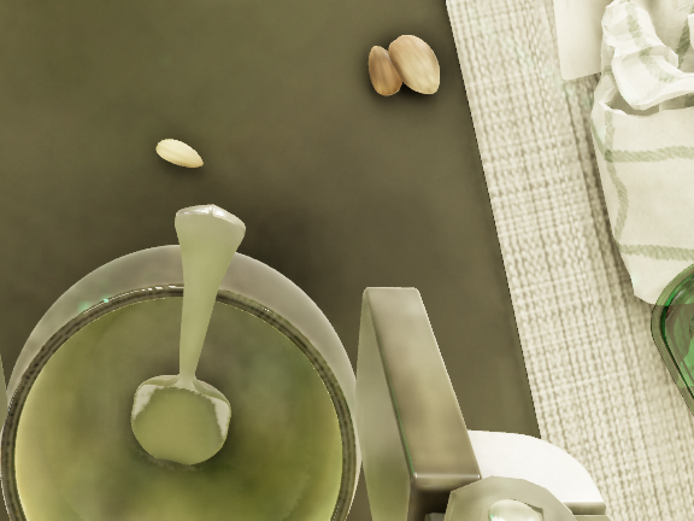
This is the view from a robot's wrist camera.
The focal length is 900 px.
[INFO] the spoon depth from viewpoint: 31 cm
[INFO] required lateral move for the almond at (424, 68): right
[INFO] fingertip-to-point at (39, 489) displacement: left: 5 cm; down: 12 cm; forward: 9 cm
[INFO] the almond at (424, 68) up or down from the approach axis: down
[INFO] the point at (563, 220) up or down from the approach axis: down
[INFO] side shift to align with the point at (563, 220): right: 13 cm
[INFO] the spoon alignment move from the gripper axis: left: 2 cm; down: 12 cm
